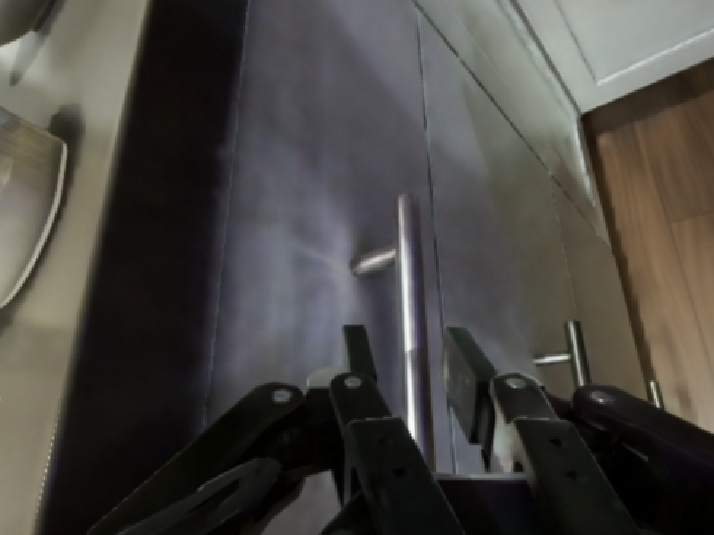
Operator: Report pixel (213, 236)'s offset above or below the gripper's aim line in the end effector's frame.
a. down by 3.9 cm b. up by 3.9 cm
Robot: b. up by 3.9 cm
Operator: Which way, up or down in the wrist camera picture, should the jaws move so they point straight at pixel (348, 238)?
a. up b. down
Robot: a. up
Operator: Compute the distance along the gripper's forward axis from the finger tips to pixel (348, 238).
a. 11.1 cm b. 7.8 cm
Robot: b. 7.8 cm
